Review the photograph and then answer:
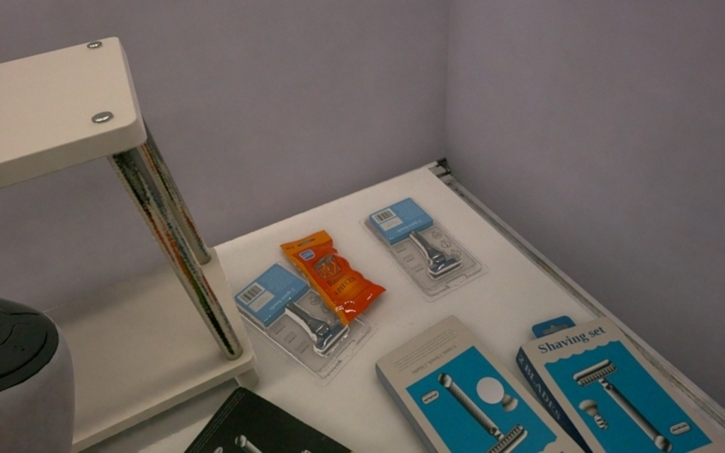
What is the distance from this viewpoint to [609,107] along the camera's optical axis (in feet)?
1.573

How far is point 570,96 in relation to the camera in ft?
1.714

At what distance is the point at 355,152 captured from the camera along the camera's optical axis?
74.2 centimetres

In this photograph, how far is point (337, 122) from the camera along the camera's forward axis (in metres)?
0.691

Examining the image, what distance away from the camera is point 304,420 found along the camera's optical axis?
0.481 m

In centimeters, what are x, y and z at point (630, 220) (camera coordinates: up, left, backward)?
(0.7, -31.4, -51.1)

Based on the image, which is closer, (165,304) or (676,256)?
(676,256)

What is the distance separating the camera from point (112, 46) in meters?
0.388

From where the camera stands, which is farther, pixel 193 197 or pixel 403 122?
pixel 403 122

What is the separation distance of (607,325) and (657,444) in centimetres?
12.9

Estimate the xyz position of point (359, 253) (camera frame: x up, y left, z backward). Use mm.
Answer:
(-40, 5, -659)

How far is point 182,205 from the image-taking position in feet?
1.692

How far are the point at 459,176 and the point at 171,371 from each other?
582 millimetres

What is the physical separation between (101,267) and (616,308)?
73.5 cm

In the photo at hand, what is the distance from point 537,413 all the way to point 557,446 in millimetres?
33

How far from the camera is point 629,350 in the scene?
468 millimetres

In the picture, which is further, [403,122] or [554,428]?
[403,122]
